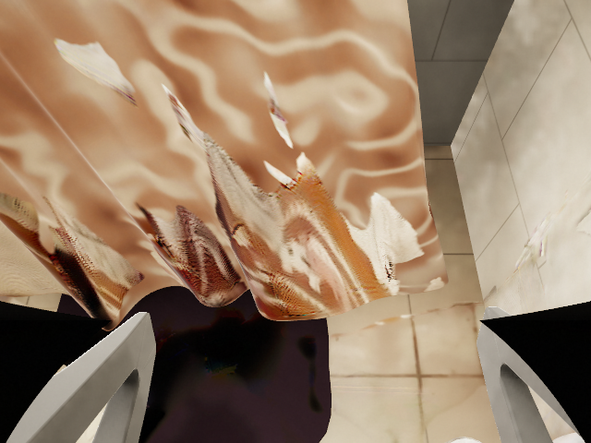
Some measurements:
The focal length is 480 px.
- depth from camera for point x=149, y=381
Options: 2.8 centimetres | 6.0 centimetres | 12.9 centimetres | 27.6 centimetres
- 12.9 centimetres
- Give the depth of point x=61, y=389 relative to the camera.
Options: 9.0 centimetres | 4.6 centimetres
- 9.0 centimetres
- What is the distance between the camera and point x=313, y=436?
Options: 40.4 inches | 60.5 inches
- 40.4 inches
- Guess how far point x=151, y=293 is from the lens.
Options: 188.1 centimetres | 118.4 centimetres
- 118.4 centimetres
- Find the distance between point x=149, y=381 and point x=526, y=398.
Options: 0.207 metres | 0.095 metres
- 0.095 metres
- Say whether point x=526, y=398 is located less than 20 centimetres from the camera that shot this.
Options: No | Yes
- Yes
